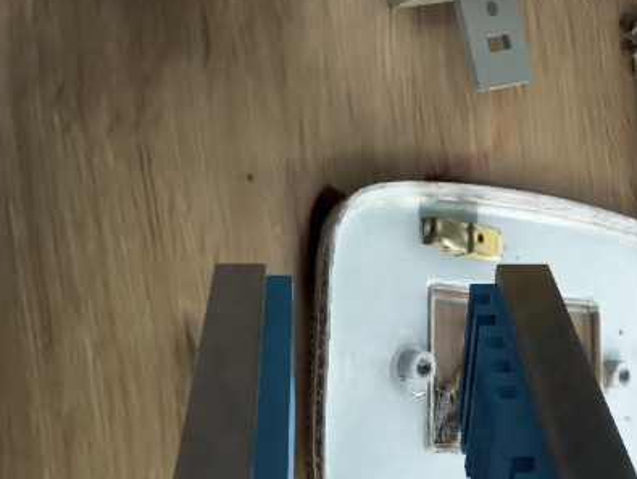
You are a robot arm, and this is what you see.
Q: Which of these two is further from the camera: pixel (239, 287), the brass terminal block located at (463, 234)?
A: the brass terminal block located at (463, 234)
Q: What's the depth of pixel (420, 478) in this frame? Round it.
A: 25 centimetres
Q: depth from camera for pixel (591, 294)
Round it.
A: 28 centimetres
